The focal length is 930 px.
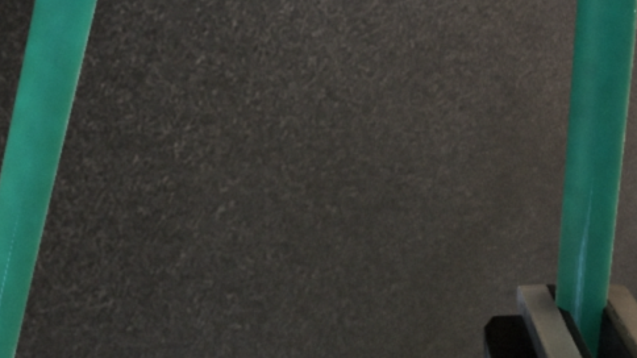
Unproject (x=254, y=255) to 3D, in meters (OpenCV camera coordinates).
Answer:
(-0.129, 0.156, 1.897)

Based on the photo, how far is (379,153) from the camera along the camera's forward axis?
83.29 inches

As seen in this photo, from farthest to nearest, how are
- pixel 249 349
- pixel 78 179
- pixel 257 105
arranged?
pixel 249 349 → pixel 257 105 → pixel 78 179

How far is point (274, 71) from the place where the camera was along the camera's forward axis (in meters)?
1.81

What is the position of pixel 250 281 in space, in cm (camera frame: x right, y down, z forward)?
(-13.8, 20.7, 190.7)

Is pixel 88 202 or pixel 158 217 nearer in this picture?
pixel 88 202

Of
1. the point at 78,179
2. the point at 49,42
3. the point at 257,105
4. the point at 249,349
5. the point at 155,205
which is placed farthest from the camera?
the point at 249,349

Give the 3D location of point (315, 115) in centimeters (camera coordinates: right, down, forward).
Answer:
(-0.7, -13.2, 192.8)

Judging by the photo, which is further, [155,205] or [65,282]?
[155,205]

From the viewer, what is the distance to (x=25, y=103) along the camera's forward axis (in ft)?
0.46

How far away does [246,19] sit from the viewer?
5.674ft

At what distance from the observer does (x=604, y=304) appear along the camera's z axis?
148 mm

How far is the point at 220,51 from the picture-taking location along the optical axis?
1.70 meters

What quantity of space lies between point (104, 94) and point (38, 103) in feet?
4.74

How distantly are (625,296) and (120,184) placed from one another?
1511 millimetres

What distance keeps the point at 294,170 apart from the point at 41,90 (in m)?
1.78

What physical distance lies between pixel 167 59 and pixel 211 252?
39.8cm

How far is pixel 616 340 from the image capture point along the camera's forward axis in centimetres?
14.0

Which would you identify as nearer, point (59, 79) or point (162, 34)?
point (59, 79)

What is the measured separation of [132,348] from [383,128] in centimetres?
75.2

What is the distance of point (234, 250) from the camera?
1853mm

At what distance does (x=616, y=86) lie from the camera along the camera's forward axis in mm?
127

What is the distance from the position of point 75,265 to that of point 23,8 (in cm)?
44.1
